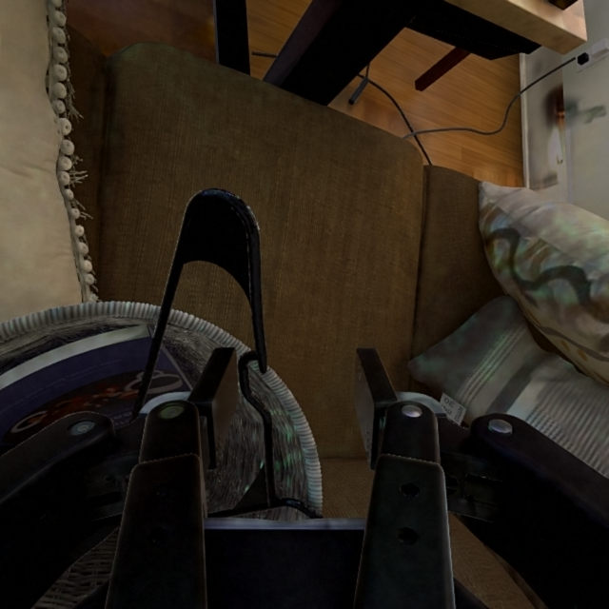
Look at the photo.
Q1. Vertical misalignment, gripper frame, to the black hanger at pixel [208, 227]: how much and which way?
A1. up: 4.1 cm

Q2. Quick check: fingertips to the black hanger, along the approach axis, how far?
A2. roughly 8.3 cm

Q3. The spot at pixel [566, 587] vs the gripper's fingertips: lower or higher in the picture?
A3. lower

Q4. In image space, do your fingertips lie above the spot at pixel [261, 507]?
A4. yes

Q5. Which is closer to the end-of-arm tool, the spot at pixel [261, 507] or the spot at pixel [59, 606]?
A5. the spot at pixel [261, 507]

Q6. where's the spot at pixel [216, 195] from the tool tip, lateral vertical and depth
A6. left: 4.1 cm, up: 5.8 cm and forward: 7.4 cm

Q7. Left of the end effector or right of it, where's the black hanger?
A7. left

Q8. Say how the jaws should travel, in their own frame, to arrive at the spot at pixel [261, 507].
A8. left: 3.1 cm, down: 18.0 cm and forward: 11.5 cm

